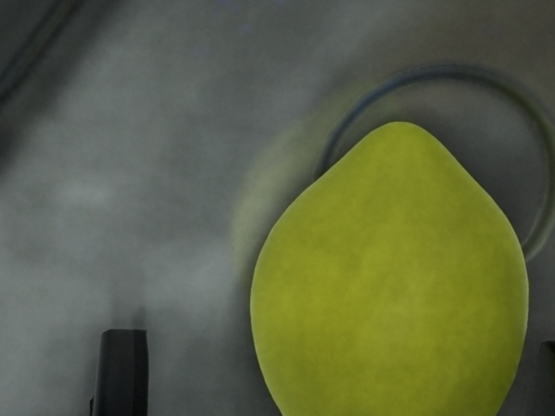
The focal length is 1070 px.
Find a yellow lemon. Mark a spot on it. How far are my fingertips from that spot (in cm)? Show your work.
Where the fingertips would meet: at (331, 375), depth ≈ 17.0 cm
Yellow lemon: at (357, 374), depth ≈ 14.8 cm
Ahead = object depth − fingertip depth = 14.8 − 17.0 = -2.2 cm
Right of the fingertips ≈ 0.0 cm
Down from the fingertips ≈ -0.2 cm
Distance = √(ahead² + right² + down²) = √((-2.2)² + 0.0² + (-0.2)²) = 2.2 cm
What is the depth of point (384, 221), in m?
0.148
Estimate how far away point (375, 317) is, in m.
0.146
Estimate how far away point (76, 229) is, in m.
0.181
